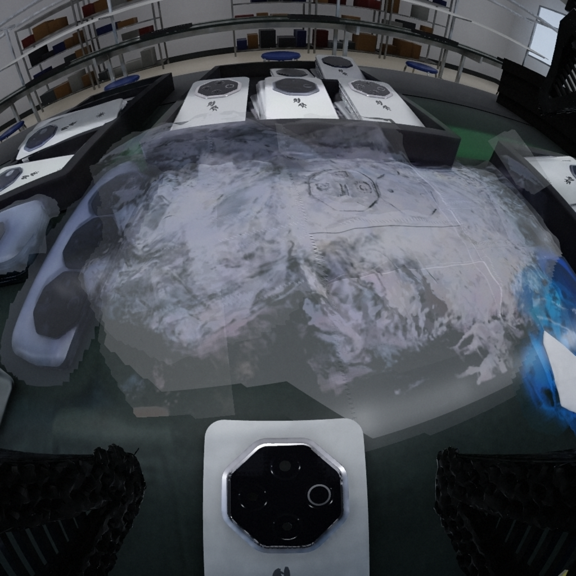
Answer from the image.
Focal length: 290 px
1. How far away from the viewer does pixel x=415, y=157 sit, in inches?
9.1 inches
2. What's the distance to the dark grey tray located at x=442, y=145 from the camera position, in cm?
21.8 centimetres
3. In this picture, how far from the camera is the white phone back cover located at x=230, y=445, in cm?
11.8 centimetres
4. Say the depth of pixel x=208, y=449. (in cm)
11.6 centimetres
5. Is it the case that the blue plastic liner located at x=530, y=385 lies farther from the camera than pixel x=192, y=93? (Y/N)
N
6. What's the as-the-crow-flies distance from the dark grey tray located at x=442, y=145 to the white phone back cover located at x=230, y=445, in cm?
28.5 centimetres
